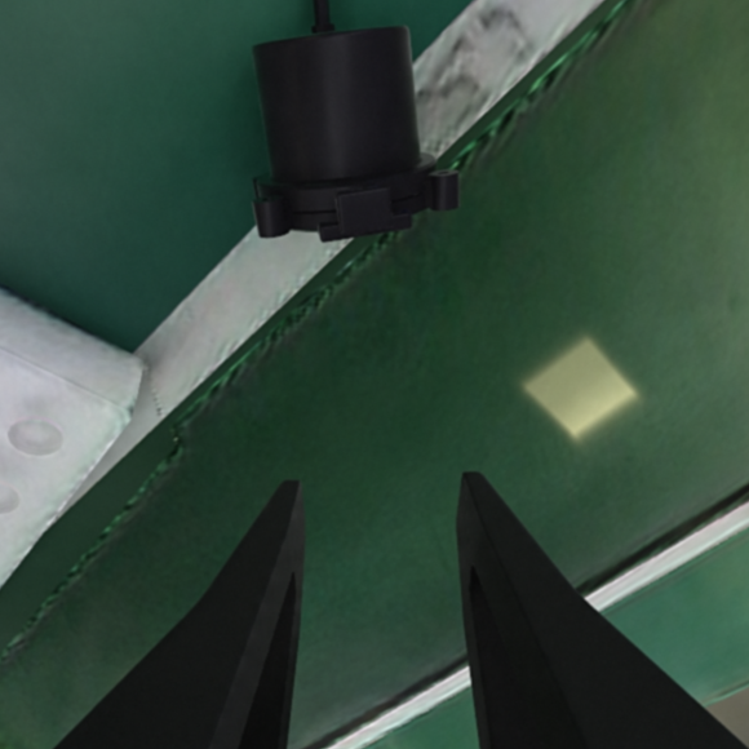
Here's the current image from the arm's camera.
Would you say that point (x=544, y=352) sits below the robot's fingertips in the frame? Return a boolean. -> False.
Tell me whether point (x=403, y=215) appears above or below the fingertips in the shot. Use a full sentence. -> In the shot, point (x=403, y=215) is above the fingertips.
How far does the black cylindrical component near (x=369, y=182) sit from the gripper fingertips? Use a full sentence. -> The black cylindrical component sits 125 millimetres from the gripper's fingertips.
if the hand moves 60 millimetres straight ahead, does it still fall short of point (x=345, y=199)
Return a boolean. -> true
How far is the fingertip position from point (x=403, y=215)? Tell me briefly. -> Distance from the fingertips to point (x=403, y=215): 123 millimetres.
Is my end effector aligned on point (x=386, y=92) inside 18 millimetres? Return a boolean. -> false
